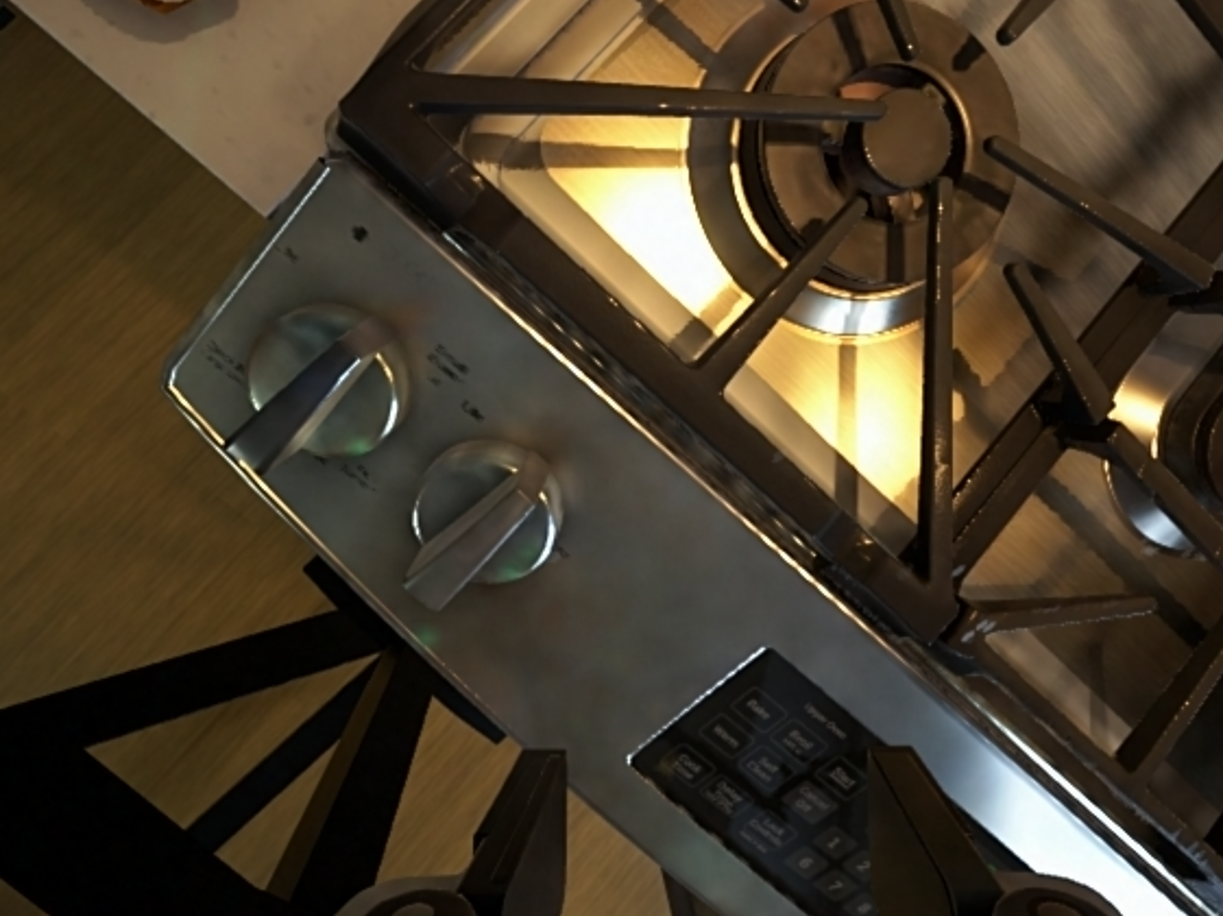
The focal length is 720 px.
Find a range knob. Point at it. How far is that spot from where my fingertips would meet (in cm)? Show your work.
Where the fingertips would meet: at (718, 812), depth ≈ 11.3 cm
Range knob: at (509, 502), depth ≈ 22.4 cm
Forward = object depth - fingertip depth = 22.4 - 11.3 = 11.1 cm
Right of the fingertips ≈ -6.1 cm
Down from the fingertips ≈ -2.7 cm
Distance = √(forward² + right² + down²) = √(11.1² + (-6.1)² + (-2.7)²) = 13.0 cm
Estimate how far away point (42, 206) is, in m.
1.002
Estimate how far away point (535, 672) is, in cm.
28.4
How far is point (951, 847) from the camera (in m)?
0.084
